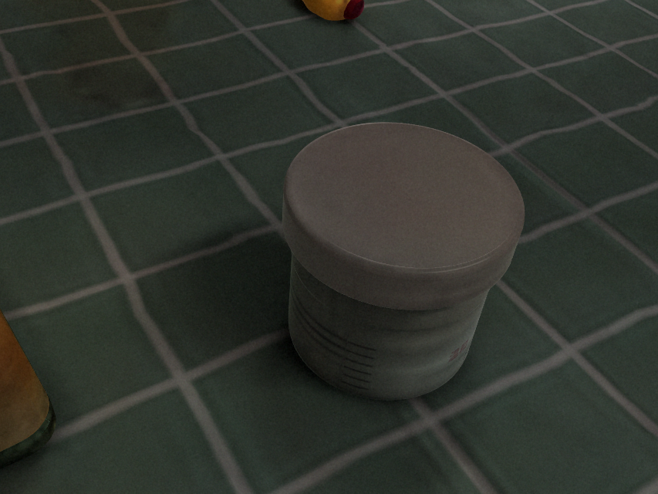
In terms of distance from the camera, does the point at 346,276 exceed the point at 342,361? Answer: No
Along the viewing direction, how far away is the point at 70,40, in cm? Answer: 29.3
Could you work out the distance between the point at 70,40 and the point at 232,135, in cm? Answer: 9.5
Which of the point at 362,307 or the point at 232,135 is the shorter distance from the camera? Answer: point at 362,307
Measured from the camera, is the point at 496,438 farther than the point at 102,232? Answer: No
Please compute the straight-line distance between the point at 342,361 and the point at 102,232. Answer in cm. Answer: 8.8
